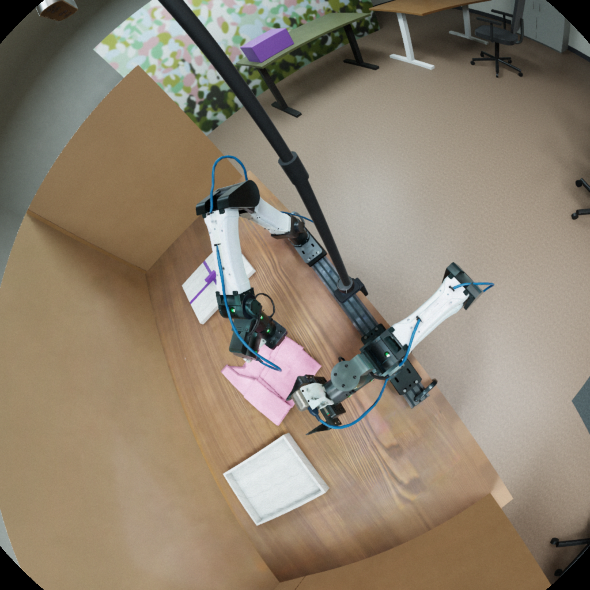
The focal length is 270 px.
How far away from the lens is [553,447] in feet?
2.617

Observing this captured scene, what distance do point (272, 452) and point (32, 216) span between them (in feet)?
4.381

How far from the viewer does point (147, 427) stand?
2.397 feet

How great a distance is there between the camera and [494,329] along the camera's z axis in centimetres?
118.1

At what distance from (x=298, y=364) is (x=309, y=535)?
59.0 centimetres

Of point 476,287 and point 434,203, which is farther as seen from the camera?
point 434,203

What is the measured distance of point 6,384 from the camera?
365 millimetres

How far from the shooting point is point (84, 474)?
0.422 m

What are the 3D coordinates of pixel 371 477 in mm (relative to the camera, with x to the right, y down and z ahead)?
(219, 520, 617)

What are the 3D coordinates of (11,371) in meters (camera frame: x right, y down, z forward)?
(-0.752, 0.204, 0.396)

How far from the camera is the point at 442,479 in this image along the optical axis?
0.535 m

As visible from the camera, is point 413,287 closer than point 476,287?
No

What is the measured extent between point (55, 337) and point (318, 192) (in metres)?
1.886

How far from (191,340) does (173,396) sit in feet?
0.805

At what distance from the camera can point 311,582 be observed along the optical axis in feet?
1.606

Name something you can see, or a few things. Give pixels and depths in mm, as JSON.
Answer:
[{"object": "box", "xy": [280, 471], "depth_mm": 720}]

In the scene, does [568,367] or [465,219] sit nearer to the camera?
[568,367]

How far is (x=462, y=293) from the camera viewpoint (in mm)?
471
